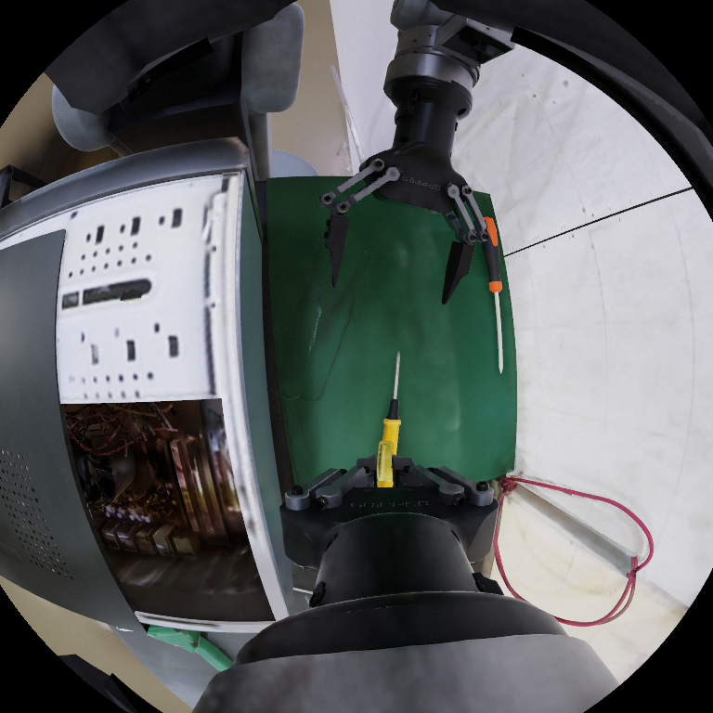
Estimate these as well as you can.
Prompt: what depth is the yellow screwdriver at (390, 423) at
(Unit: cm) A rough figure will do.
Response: 32 cm

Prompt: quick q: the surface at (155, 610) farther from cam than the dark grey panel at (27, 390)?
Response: Yep

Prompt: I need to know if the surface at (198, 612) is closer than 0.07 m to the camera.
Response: Nope

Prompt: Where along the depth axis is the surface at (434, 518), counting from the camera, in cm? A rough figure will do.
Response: 8 cm

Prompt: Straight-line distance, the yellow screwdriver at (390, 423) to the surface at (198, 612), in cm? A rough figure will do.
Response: 29 cm

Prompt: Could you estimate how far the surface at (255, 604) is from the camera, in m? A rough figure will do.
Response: 0.19 m

